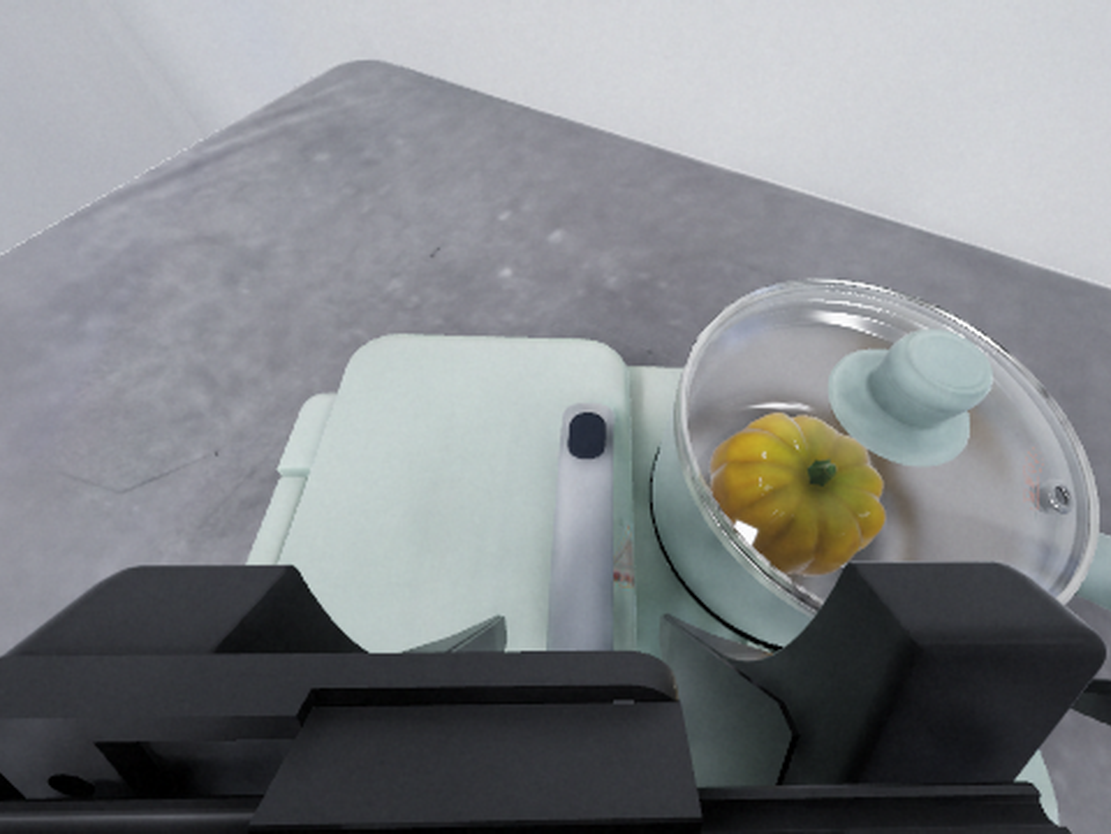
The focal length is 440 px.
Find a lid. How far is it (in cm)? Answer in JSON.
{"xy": [857, 427], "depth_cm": 15.5}
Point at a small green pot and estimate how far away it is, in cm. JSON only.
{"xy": [734, 573], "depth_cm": 16.6}
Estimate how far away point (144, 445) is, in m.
0.319
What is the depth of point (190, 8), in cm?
69.1
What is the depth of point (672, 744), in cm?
3.2
